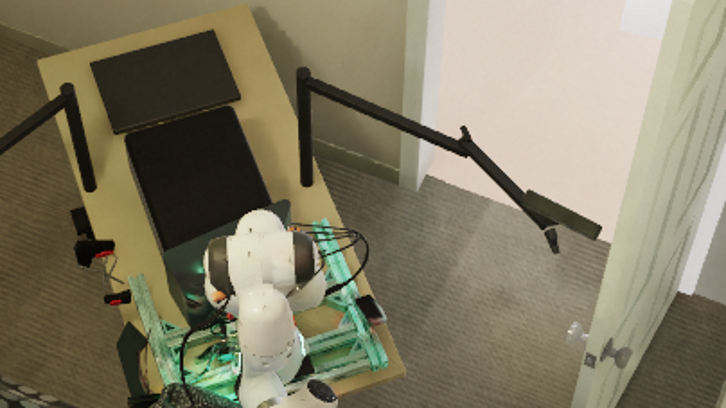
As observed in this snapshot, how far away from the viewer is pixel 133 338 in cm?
378.4

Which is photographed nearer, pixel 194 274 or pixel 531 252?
pixel 194 274

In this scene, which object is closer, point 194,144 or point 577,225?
point 577,225

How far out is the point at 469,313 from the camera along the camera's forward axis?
466.3 cm

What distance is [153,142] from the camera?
3.883m

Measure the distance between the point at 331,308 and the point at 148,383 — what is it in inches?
18.97

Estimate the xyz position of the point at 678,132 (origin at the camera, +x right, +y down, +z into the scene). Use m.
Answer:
(0.627, -0.143, 3.211)

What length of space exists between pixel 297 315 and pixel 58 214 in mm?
1267

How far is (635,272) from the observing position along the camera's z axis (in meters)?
3.570

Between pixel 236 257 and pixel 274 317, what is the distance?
134 mm

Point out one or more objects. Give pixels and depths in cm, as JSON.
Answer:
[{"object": "laptop", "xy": [137, 81], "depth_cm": 419.7}]

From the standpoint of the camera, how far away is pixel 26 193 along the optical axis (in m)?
4.873

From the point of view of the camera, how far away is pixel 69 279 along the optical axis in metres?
4.706

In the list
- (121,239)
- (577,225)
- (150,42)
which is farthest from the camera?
(150,42)

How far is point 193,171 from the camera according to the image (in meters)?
3.838

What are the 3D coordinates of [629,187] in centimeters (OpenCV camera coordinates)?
(51.2, -3.1, 309.6)

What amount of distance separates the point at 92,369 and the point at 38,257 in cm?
41.5

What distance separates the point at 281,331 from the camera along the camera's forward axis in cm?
308.4
